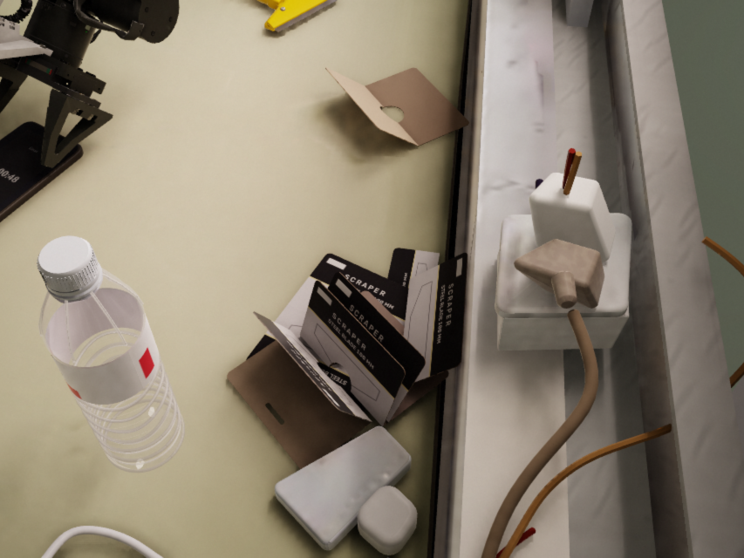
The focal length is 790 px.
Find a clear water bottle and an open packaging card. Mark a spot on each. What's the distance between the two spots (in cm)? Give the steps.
Clear water bottle: pixel (94, 370), depth ≈ 50.0 cm
Open packaging card: pixel (261, 377), depth ≈ 66.7 cm
Gap across the image ≈ 8.1 cm
Depth gap = 66.7 − 50.0 = 16.7 cm
Distance = √(gap across the image² + depth gap²) = √(8.1² + 16.7²) = 18.6 cm
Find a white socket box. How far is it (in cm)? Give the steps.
Pixel: (549, 259)
Edges: (497, 260), (629, 265)
Span in the image = √((629 − 497)² + (265 − 260)²) = 132 px
Real span ≈ 8.6 cm
Distance from the camera = focal length × real span / span in the image = 790 × 8.6 / 132 = 51.5 cm
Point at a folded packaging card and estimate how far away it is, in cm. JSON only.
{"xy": [369, 378], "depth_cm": 63.4}
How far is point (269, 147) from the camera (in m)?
0.841
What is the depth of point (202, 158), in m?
0.831
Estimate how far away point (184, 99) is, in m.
0.886
